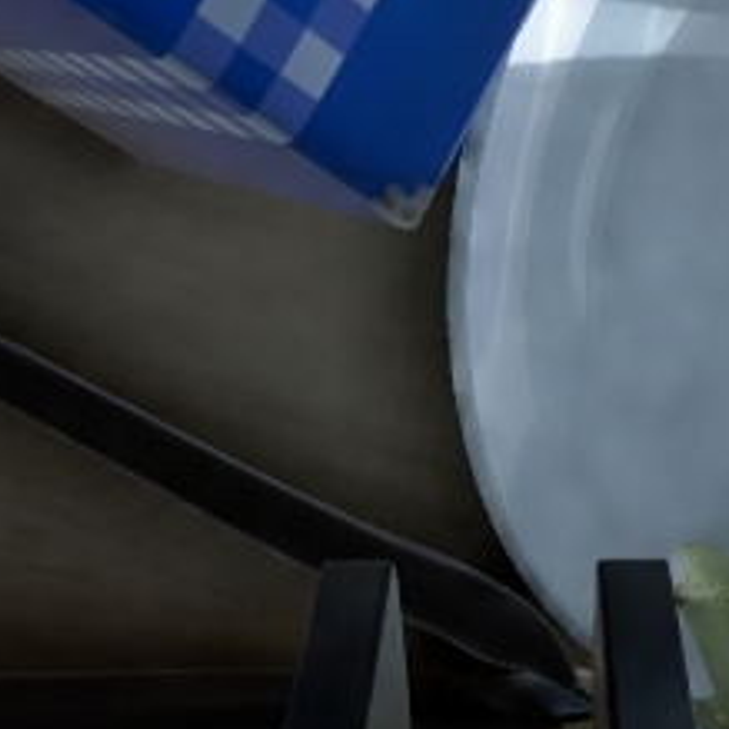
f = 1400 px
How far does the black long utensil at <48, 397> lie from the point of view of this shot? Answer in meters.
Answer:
0.175
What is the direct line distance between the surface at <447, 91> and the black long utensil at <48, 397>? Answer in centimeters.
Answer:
7.2
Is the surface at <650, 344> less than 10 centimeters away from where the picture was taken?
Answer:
No
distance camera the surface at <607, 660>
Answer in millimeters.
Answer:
113
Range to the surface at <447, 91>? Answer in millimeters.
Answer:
125
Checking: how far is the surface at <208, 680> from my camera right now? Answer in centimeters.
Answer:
20.7
